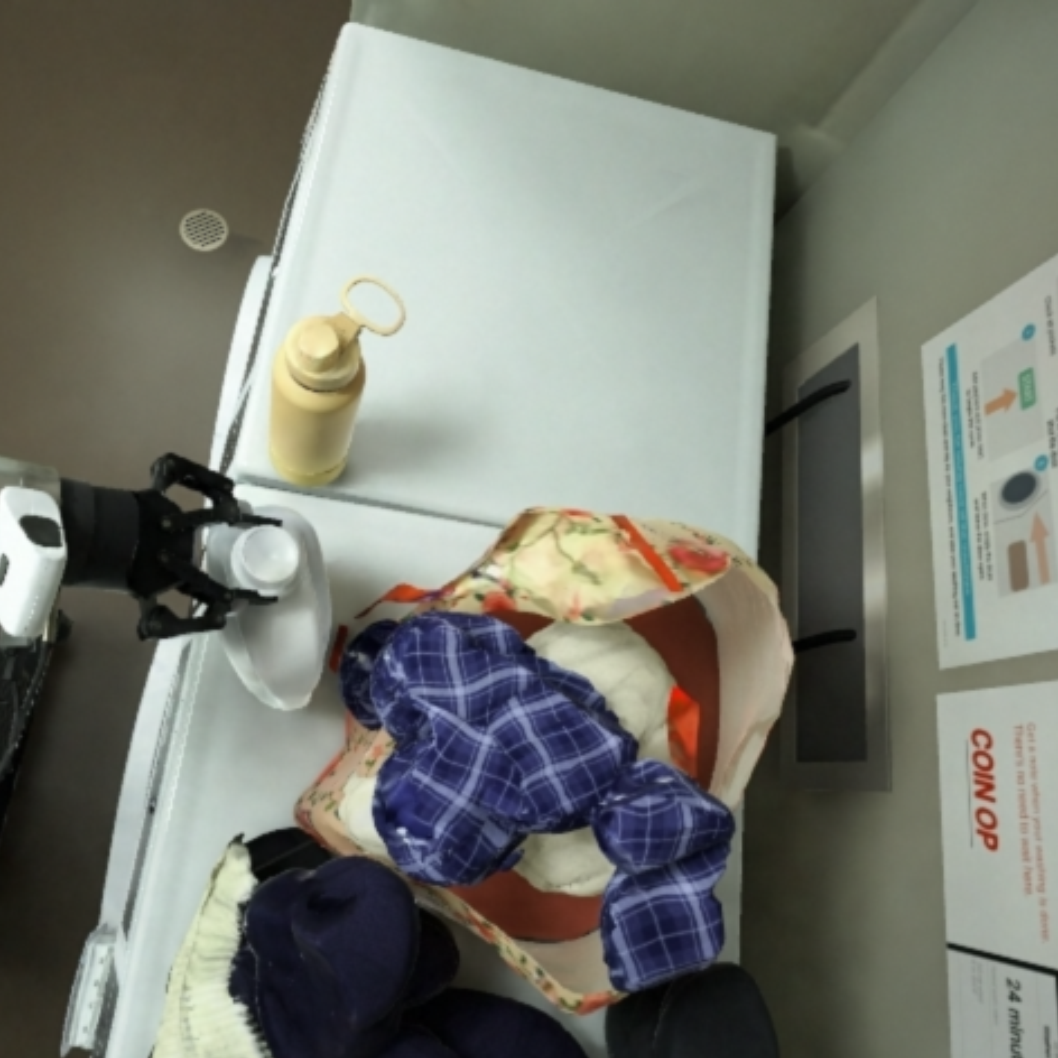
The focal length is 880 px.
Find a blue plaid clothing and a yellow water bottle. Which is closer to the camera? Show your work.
Blue plaid clothing: pixel (548, 772), depth ≈ 74.0 cm
Yellow water bottle: pixel (308, 451), depth ≈ 92.5 cm
Compare the depths: 74.0 < 92.5
Closer to the camera: blue plaid clothing
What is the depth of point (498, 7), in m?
1.270
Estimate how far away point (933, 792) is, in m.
0.944
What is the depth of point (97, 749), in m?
1.975
